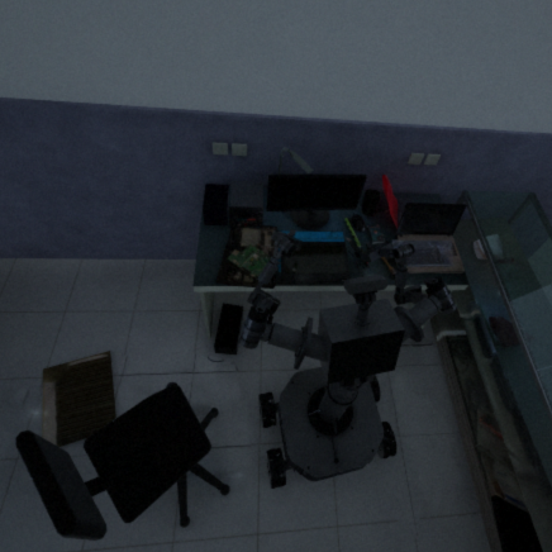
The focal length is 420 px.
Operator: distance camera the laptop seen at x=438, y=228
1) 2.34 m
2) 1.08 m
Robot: 1
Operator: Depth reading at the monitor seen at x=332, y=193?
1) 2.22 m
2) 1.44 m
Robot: 1
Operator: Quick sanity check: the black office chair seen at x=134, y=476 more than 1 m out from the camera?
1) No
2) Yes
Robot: 2
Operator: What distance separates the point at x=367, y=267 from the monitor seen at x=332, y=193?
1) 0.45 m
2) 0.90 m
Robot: 1
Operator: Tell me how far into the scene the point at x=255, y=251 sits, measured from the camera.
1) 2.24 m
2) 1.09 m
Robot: 1
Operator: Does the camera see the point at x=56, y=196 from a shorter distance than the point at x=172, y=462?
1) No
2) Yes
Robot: 1
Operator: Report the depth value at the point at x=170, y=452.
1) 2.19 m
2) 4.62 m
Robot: 1
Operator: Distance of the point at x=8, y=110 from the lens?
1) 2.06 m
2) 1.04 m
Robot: 1
